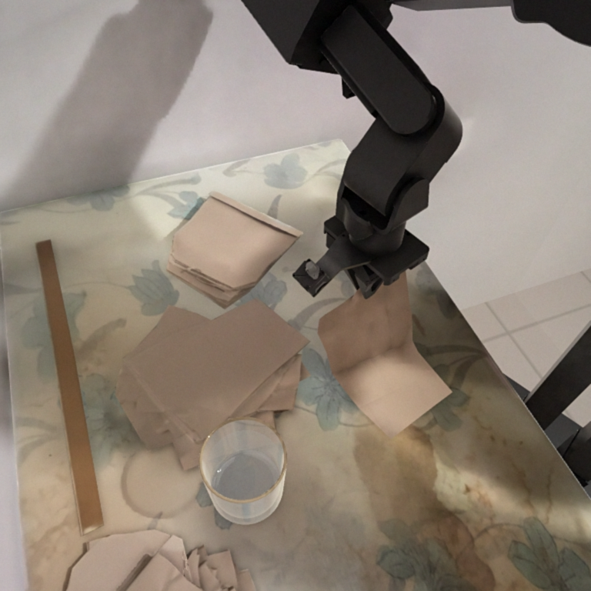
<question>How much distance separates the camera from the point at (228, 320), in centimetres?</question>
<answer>72.7</answer>
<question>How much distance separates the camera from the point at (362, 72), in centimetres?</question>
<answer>48.2</answer>
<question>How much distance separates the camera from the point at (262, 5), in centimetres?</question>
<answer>54.2</answer>
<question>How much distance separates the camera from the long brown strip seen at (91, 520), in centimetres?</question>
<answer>57.4</answer>
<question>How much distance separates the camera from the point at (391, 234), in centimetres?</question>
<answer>52.8</answer>
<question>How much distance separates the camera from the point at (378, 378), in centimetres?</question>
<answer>68.4</answer>
